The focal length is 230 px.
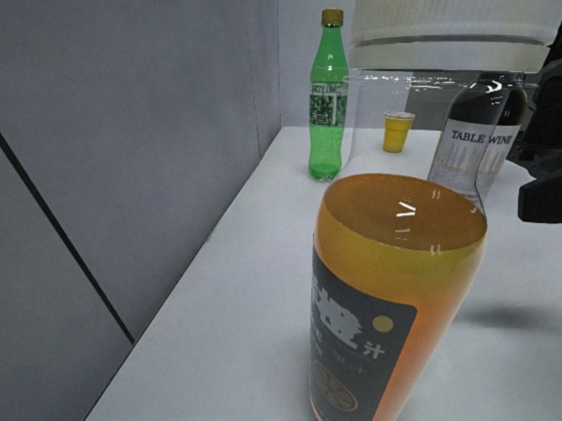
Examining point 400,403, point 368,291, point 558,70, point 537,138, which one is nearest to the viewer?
point 368,291

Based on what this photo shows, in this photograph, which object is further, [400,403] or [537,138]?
[537,138]

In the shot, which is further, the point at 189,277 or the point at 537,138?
the point at 537,138

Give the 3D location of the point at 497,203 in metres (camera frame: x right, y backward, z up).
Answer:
(0.350, -0.314, 0.011)

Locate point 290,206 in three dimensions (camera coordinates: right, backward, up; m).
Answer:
(0.020, -0.343, 0.006)

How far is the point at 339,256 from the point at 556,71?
766 millimetres

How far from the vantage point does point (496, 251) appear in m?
0.226

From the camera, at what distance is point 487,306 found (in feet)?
0.566

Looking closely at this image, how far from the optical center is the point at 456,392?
0.128 metres

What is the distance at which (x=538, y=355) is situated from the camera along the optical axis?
13.7cm

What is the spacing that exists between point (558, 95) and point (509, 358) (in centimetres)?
65.9

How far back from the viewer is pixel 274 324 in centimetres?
18.3

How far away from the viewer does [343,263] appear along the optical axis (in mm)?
59

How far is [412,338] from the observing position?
6.0 centimetres

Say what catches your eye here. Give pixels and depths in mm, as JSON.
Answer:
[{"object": "green soda bottle", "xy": [331, 99], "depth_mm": 335}, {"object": "orange juice bottle", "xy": [393, 207], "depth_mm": 49}]

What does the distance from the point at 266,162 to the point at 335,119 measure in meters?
0.204

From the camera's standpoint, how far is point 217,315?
196 millimetres

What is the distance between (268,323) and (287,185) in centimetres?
25.9
